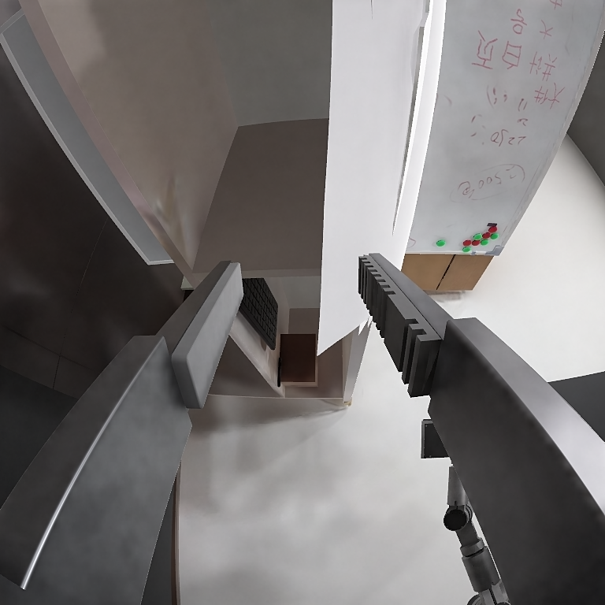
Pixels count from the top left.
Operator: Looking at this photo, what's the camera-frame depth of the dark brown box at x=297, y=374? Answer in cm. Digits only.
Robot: 90.9
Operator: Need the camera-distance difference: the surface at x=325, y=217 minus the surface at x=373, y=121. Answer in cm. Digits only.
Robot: 2.1
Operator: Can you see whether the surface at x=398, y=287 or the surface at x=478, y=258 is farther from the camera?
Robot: surface at x=478, y=258
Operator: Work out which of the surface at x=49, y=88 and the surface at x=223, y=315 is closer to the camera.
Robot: surface at x=223, y=315
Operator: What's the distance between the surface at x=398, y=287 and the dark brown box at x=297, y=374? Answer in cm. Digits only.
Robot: 86.9
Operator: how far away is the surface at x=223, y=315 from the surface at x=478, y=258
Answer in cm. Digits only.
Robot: 110.1
